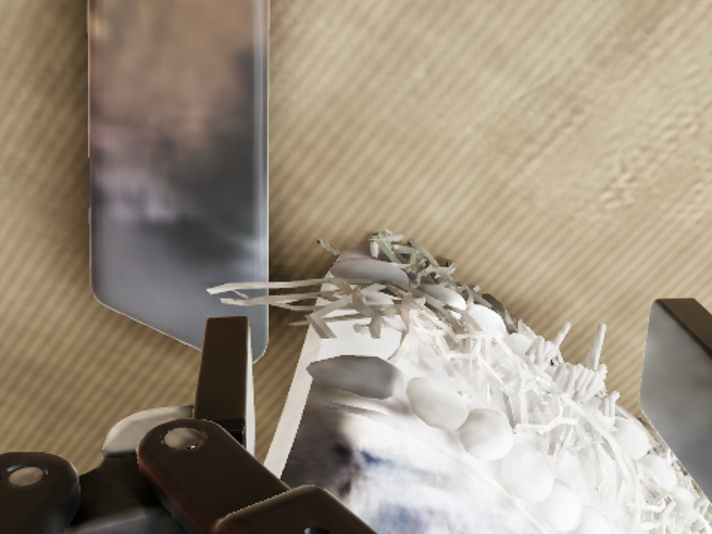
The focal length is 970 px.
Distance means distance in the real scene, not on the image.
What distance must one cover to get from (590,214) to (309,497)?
20.2 centimetres

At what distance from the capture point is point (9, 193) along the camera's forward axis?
266mm

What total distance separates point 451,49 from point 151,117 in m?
0.079

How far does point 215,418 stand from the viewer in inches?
5.01

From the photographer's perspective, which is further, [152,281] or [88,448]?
[88,448]

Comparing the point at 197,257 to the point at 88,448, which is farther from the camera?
the point at 88,448

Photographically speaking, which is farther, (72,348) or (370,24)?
(72,348)

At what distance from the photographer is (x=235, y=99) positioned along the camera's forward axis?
0.789 feet

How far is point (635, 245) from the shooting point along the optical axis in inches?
11.45

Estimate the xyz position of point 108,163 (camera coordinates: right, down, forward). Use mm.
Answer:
(-63, -26, 245)

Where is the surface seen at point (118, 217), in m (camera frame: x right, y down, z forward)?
(-0.063, -0.013, 0.254)

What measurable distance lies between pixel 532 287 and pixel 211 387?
176mm

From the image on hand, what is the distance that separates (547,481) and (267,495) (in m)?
0.164

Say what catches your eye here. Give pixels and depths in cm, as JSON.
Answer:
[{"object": "dark flat slab", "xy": [203, 12], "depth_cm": 22.9}]

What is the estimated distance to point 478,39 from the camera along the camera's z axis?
0.828 feet

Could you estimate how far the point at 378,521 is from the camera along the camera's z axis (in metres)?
0.238

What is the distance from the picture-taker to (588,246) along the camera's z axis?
289 millimetres

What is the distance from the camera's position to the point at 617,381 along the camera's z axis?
320mm
